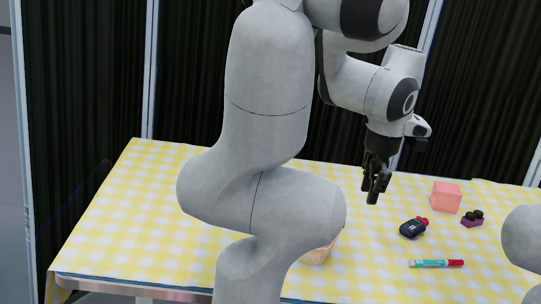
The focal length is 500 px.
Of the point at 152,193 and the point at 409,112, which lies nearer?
the point at 409,112

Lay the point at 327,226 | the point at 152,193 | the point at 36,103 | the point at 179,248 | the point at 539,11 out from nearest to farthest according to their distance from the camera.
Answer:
the point at 327,226, the point at 179,248, the point at 152,193, the point at 36,103, the point at 539,11

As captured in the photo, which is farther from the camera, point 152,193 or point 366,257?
point 152,193

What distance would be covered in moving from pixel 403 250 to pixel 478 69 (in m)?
0.86

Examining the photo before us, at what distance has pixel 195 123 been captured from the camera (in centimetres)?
196.1

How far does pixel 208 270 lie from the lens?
1100mm

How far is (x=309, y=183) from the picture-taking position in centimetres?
70.5

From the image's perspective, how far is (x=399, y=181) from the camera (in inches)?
64.22

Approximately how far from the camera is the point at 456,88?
1853mm

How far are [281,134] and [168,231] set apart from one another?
69.1 cm

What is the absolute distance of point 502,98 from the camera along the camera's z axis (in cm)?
179.9

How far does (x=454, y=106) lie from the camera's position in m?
1.88

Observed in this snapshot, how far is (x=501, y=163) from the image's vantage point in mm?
1873

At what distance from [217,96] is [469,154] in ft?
3.23

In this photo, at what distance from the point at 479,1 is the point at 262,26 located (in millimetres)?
1446

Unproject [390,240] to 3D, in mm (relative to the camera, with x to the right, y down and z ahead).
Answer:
(311, 230, 1308)

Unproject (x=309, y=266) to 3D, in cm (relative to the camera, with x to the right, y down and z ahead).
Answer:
(9.1, 26.6, 116.1)

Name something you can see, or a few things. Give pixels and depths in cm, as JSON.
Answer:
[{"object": "coral cube", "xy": [450, 203], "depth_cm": 146.9}, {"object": "small purple brick", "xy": [472, 220], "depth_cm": 141.4}, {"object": "black bottle", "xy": [410, 230], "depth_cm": 131.6}]
